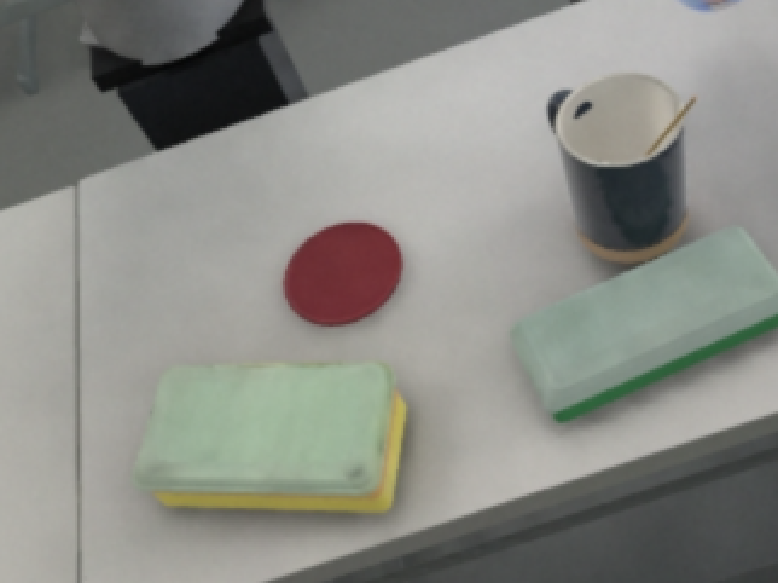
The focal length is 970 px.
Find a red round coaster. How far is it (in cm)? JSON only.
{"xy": [322, 293], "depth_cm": 69.7}
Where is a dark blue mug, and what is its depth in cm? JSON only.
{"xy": [607, 180], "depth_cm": 58.2}
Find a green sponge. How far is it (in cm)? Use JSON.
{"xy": [648, 337], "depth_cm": 57.8}
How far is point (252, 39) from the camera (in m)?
0.894
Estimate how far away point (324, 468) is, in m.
0.569
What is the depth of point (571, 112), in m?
0.619
